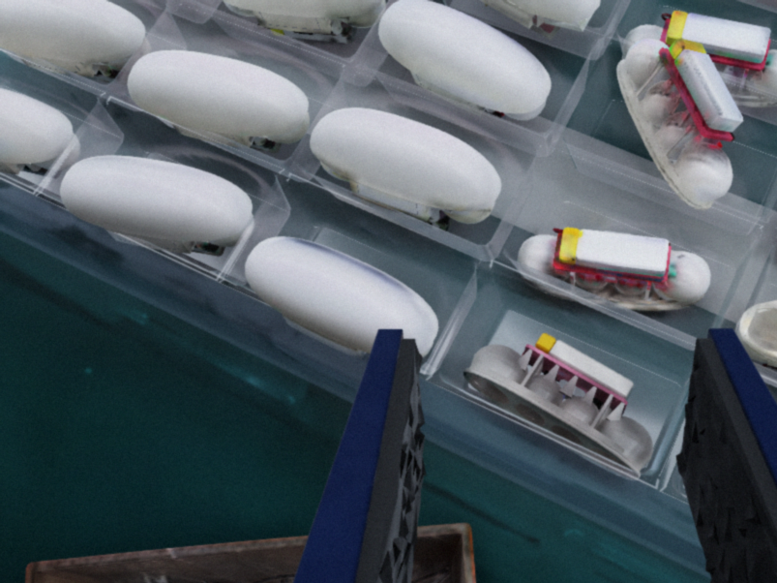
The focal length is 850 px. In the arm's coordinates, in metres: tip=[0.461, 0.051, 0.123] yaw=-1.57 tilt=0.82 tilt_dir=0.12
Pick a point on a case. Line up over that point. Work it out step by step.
Case: at (396, 167)
Spot straight below the gripper: (577, 479)
Gap right in the image ≈ -0.050 m
Gap up in the image ≈ 0.091 m
Image right, in the arm's axes = (cos(yaw), sin(yaw)) = (cos(-1.57), sin(-1.57)) = (0.001, -1.000)
Image up, in the arm's axes = (-sin(yaw), cos(yaw)) = (1.000, 0.001)
Move = gap right × image right + gap up × image up = -0.050 × (0.001, -1.000) + 0.091 × (1.000, 0.001) = (0.091, 0.050) m
Goal = tip + move = (0.461, 0.051) + (0.091, 0.050) = (0.552, 0.101) m
Distance to move = √(0.091² + 0.050²) = 0.104 m
Lined up before moving (within 0.02 m)? 0.104 ≥ 0.02, so no
